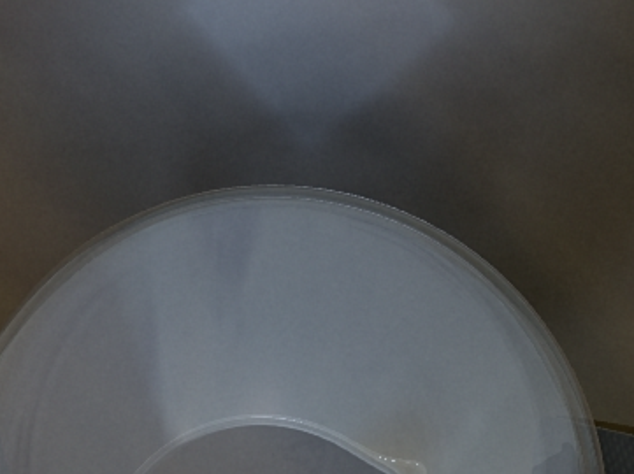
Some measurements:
Input: So how far away from us is pixel (197,114) in this picture? Reply in plain English.
Output: The z-distance from the camera to pixel (197,114) is 21.1 centimeters.
Input: What depth does the camera see pixel (422,14) at? Reply in plain English.
Output: The depth of pixel (422,14) is 20.3 centimeters.
Input: Where along the depth axis is pixel (543,248), counting from the camera? Reply in plain English.
Output: Seen from the camera, pixel (543,248) lies at a depth of 21.9 centimeters.
Input: In this image, is pixel (464,25) over 10 centimeters away from the camera?
Output: yes
Input: Estimate how far from the lens pixel (538,162) is. Reply in plain English.
Output: The range from the camera to pixel (538,162) is 21.3 centimeters.
Input: How far into the scene is pixel (0,97), counting from the camera? Reply in plain English.
Output: From where the picture was taken, pixel (0,97) is about 21.1 centimeters away.
